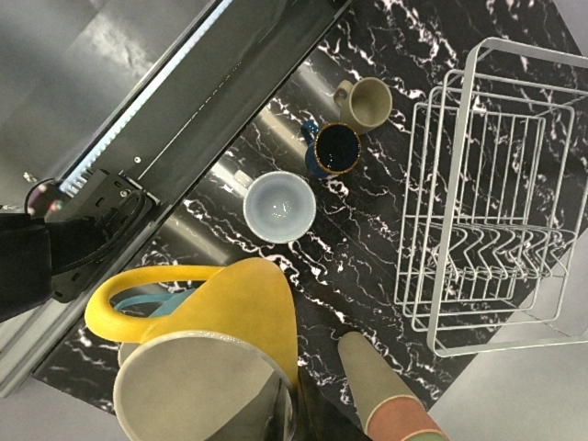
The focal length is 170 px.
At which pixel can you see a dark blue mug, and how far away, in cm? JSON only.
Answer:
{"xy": [333, 153], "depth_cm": 29.1}

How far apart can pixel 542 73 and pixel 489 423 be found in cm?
71.3

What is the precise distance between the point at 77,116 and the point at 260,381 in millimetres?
405

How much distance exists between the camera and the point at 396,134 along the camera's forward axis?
315mm

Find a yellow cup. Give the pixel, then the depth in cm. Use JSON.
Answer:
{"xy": [220, 319], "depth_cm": 7.4}

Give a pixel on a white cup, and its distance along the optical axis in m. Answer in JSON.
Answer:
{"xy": [276, 198], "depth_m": 0.275}

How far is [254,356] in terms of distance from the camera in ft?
0.447

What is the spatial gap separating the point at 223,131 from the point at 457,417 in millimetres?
766

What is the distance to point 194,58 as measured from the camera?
25.2 centimetres

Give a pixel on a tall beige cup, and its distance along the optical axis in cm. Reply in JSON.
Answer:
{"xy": [377, 375], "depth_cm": 25.3}

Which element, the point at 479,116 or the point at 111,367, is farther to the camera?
the point at 479,116

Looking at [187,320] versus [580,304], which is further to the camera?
[580,304]

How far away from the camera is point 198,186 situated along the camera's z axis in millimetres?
280

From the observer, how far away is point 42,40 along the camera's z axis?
9.06 inches

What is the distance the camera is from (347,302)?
0.343 m

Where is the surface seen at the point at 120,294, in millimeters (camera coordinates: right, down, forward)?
(-285, 122, 284)

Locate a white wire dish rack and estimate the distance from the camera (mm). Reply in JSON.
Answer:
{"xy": [452, 352], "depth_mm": 246}

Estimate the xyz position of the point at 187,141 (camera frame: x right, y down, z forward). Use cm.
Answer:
(-16.4, -12.2, 26.7)

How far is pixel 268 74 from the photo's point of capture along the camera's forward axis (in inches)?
10.68

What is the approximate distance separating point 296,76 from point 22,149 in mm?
408

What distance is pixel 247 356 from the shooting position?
0.446 feet

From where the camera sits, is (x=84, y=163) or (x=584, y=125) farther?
(x=584, y=125)

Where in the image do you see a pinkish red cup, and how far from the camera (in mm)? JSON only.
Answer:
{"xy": [382, 424], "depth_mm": 207}
